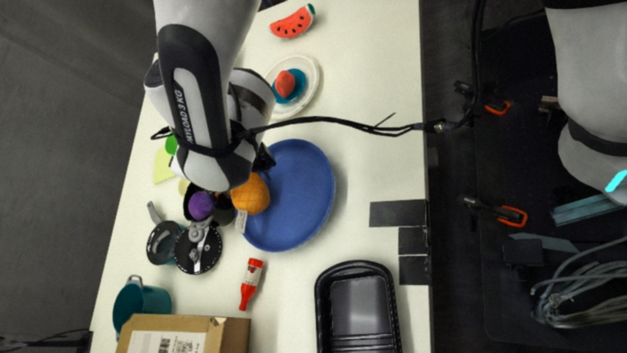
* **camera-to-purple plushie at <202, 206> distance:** 84.3 centimeters.
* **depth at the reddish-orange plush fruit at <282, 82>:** 90.2 centimeters.
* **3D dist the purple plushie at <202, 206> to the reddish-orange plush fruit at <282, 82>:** 33.6 centimeters.
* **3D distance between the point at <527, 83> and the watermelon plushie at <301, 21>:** 53.6 centimeters.
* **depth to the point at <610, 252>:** 55.0 centimeters.
